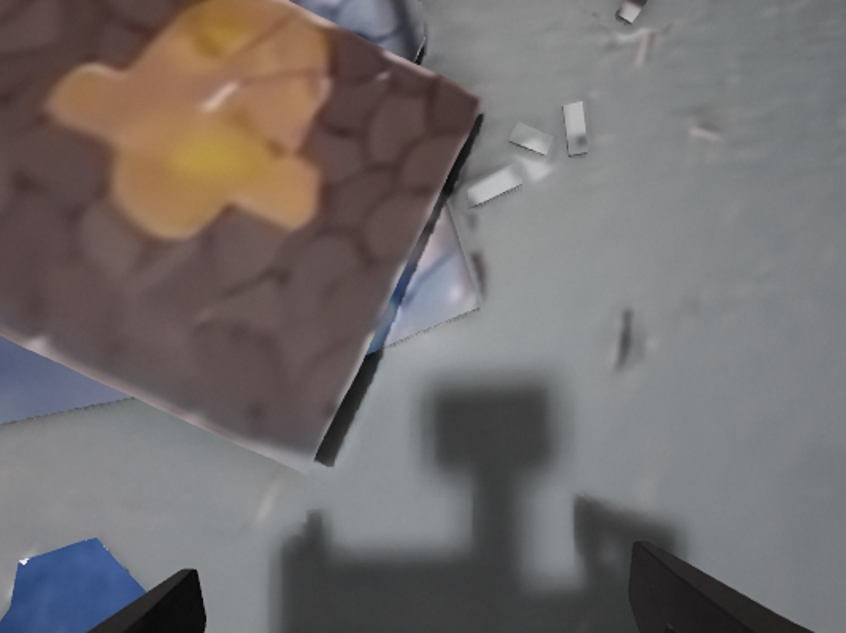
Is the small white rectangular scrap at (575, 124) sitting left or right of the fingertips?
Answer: right
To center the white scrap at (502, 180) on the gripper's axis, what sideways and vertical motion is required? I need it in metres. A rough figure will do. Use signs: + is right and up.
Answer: [0.03, 0.07]
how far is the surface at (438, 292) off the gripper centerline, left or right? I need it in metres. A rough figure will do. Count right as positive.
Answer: 0.01
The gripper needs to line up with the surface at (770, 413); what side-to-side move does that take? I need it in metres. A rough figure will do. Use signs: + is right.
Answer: 0.12
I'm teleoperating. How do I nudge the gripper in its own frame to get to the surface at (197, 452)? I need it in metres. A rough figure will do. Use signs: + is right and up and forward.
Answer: [-0.08, -0.02, 0.08]
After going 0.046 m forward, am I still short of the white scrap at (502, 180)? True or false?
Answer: True.
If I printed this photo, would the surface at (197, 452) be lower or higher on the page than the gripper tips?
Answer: Higher.
